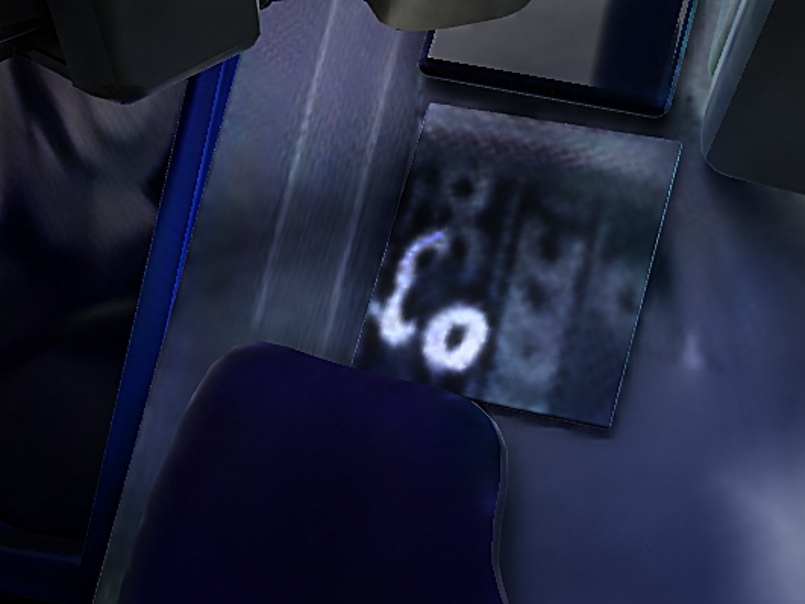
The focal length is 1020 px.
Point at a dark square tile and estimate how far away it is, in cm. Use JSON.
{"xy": [557, 270], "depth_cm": 29.9}
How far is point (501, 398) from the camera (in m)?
0.29
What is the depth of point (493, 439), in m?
0.28
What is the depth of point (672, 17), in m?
0.30
